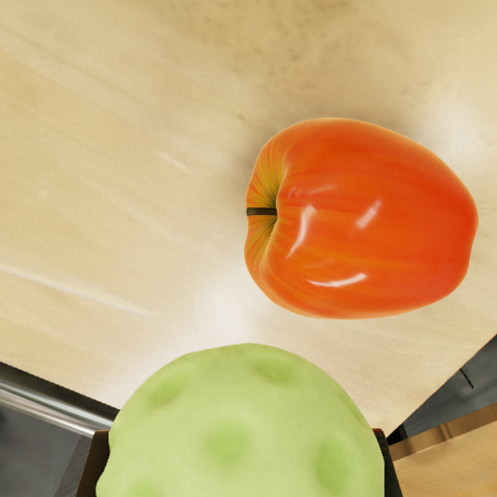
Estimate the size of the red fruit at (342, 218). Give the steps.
Physical size ≈ 8.5 cm
Edges: (247, 216), (478, 221)
Size in the image = √((478 − 247)² + (221 − 216)²) = 231 px
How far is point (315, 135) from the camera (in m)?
0.18
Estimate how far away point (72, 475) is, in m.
1.68
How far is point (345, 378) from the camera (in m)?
0.30
